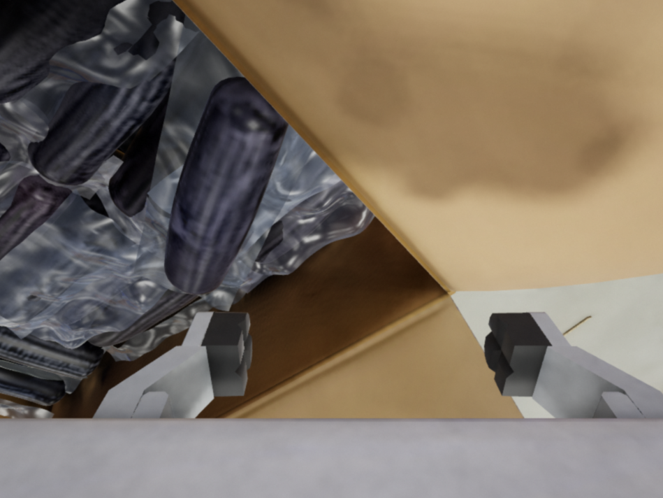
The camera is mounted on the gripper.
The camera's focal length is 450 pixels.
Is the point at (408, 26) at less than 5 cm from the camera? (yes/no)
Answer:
no
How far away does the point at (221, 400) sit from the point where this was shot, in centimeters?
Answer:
around 31.6 cm
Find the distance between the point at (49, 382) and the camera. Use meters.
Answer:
around 0.426 m
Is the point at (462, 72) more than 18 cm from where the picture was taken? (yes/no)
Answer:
no
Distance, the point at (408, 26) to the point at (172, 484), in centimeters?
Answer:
around 11.4 cm
